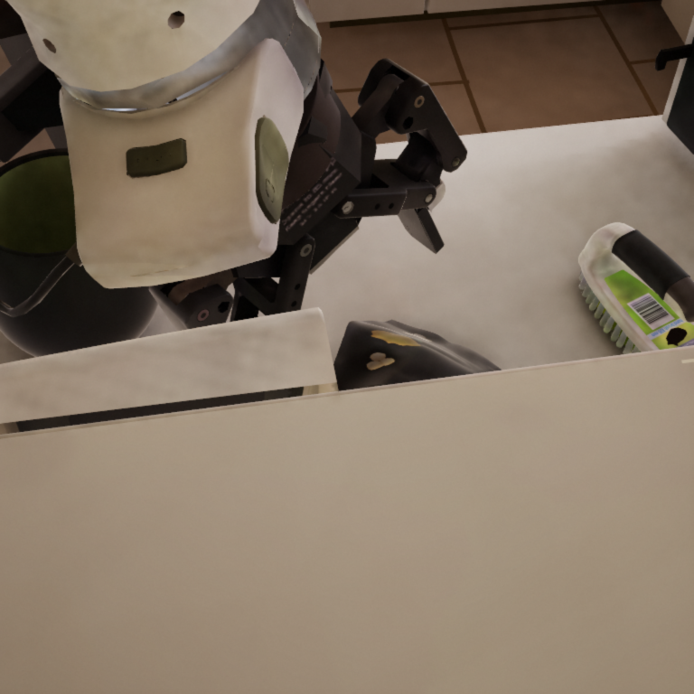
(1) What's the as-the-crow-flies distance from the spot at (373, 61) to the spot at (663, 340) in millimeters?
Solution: 1520 mm
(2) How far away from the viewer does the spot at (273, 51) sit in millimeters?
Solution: 333 mm
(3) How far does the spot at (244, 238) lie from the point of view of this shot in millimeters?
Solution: 319 mm
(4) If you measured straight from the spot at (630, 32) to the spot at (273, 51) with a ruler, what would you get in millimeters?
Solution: 1961 mm
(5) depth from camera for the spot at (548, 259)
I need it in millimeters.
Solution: 712 mm
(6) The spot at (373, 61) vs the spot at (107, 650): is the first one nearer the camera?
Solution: No
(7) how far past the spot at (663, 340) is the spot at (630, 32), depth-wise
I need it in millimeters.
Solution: 1487 mm
